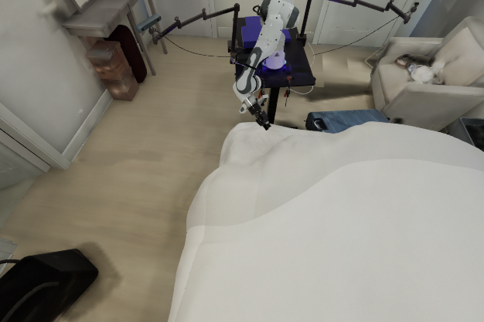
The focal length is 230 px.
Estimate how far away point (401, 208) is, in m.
1.215
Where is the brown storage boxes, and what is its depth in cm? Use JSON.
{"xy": [112, 75], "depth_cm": 251.7}
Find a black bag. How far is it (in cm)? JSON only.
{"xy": [16, 291], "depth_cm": 142.7}
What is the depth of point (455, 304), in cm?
94.7
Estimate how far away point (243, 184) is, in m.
1.227
